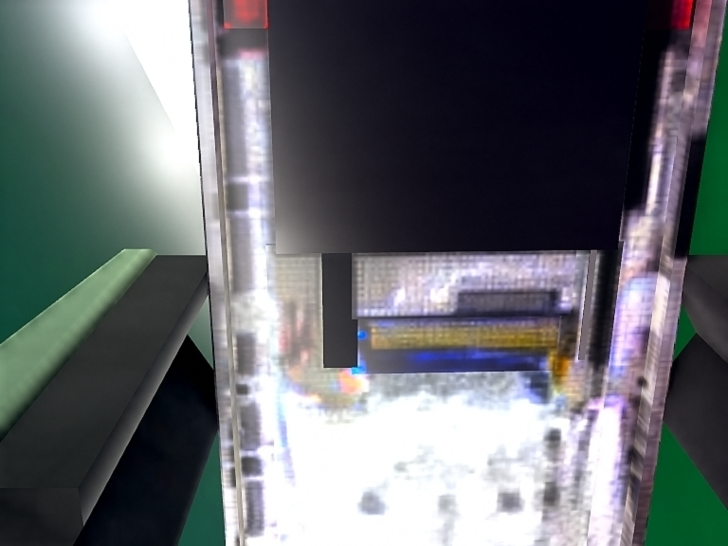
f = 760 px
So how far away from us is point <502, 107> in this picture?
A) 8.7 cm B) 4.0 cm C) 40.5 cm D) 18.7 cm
A)
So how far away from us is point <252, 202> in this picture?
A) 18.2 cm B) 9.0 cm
B)
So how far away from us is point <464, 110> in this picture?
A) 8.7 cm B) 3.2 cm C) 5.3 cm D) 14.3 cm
A)
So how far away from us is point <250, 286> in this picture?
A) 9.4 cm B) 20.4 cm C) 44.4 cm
A)
